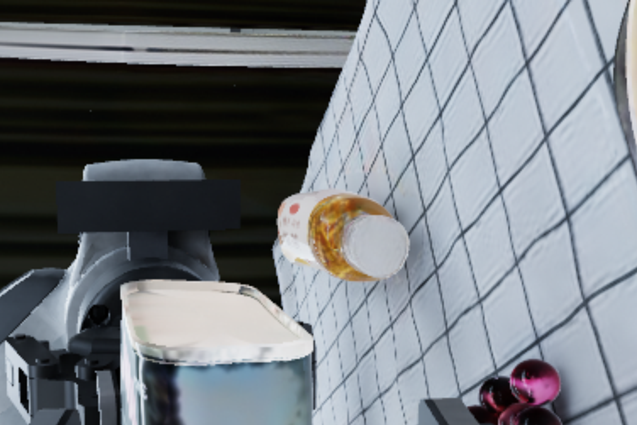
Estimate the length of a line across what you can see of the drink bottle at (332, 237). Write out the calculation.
True size ~ 5.8 cm
Edges: (328, 274), (338, 190)
Apparent size = sqrt((338 - 328)**2 + (274 - 190)**2) = 85 px
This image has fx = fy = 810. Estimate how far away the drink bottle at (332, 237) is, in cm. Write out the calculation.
Distance from the camera = focal length * true size / apparent size = 810 * 5.8 / 85 = 55.3 cm
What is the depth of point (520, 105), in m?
0.365
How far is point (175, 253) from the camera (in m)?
0.428
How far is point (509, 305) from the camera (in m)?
0.383
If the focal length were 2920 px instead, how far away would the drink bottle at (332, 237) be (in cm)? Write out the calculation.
Distance from the camera = focal length * true size / apparent size = 2920 * 5.8 / 85 = 199.2 cm
